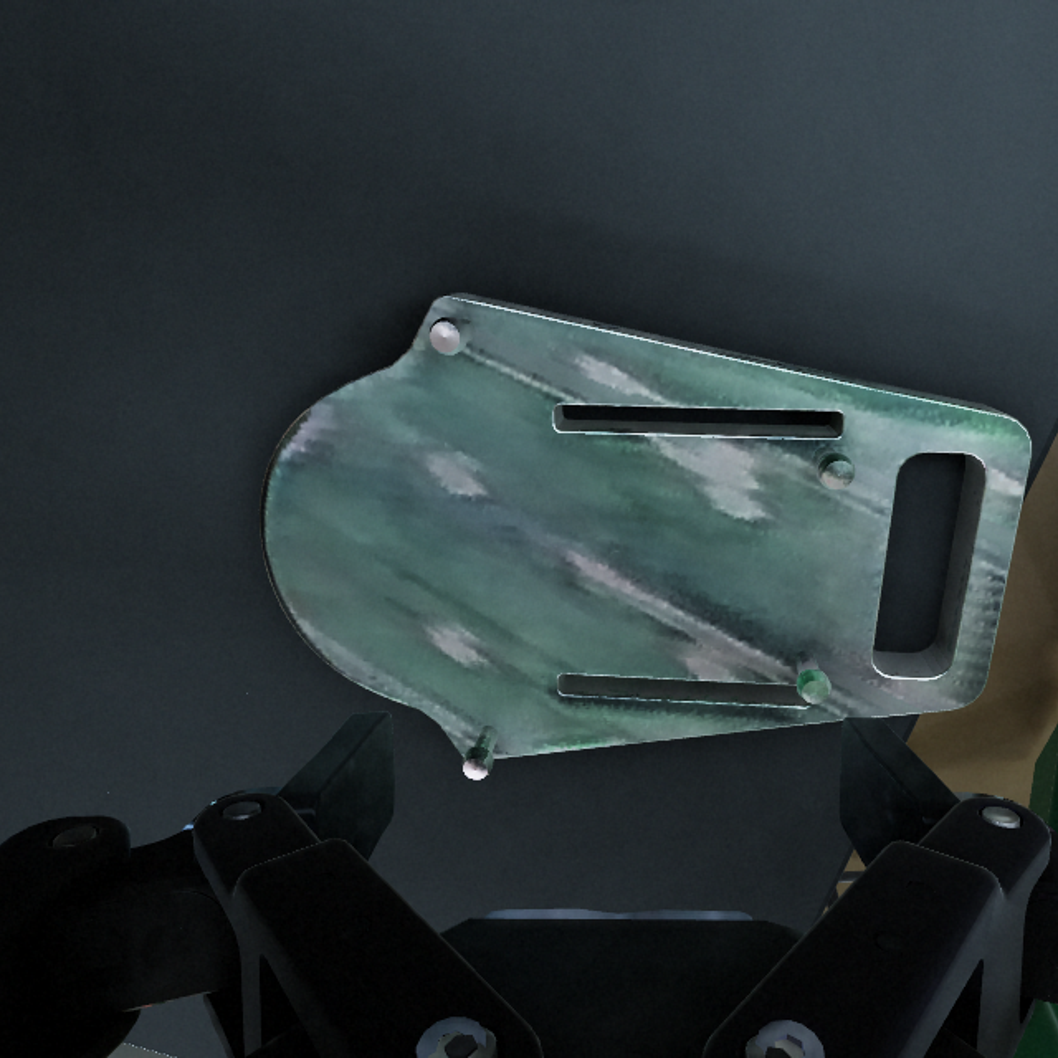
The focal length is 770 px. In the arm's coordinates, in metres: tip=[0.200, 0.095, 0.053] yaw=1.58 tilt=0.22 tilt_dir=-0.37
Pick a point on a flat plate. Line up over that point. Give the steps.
Flat plate: at (675, 579)
Spot straight below the gripper: (642, 533)
Error right in the image ~ 0.012 m
Error up in the image ~ -0.018 m
Image right, in the arm's axes = (cos(yaw), sin(yaw)) = (cos(1.58), sin(1.58)) = (-0.009, 1.000)
Image up, in the arm's axes = (-sin(yaw), cos(yaw)) = (-1.000, -0.009)
Move = error right * image right + error up * image up = 0.012 * (-0.009, 1.000) + (-0.018) * (-1.000, -0.009) = (0.018, 0.012) m
Goal = tip + move = (0.200, 0.095) + (0.018, 0.012) = (0.218, 0.107) m
Distance to move = sqrt(0.018**2 + 0.012**2) = 0.022 m
Lined up before moving (within 0.02 m)? 0.022 >= 0.02, so no
